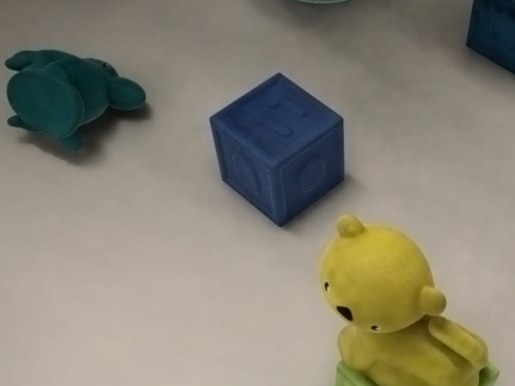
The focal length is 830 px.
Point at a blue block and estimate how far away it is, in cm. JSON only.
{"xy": [297, 146], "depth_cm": 45.2}
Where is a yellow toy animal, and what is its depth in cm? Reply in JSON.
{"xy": [433, 360], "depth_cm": 34.5}
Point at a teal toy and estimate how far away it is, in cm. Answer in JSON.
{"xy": [83, 88], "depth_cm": 49.6}
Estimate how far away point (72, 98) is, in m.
0.481
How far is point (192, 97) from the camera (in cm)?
54.9
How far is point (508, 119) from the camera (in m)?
0.540
